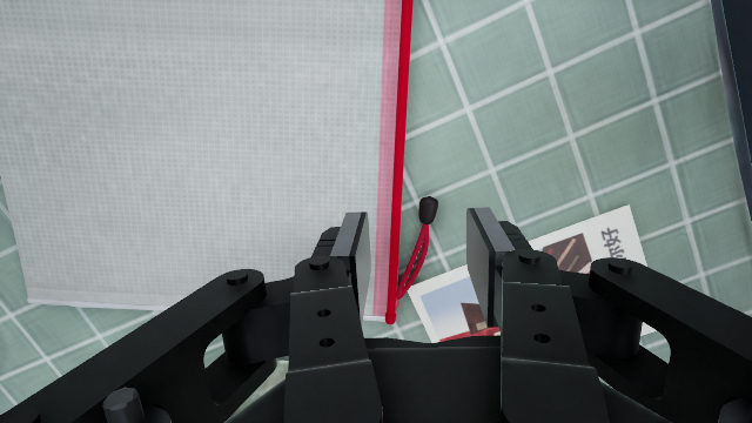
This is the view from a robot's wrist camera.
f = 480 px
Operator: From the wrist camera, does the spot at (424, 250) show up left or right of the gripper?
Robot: right
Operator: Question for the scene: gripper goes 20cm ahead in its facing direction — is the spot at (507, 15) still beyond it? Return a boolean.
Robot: False
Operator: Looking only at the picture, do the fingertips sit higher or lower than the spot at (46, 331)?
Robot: Higher
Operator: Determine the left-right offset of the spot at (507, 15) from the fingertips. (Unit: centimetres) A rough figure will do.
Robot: 5 to the right
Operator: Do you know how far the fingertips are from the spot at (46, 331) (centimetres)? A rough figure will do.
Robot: 31
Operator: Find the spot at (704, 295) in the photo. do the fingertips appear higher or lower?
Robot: Higher
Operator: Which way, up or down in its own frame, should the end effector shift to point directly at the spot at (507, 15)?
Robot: up
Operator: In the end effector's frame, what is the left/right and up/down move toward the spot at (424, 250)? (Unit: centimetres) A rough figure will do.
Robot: 1 to the right / 6 down
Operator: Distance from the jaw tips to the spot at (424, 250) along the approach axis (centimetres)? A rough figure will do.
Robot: 13
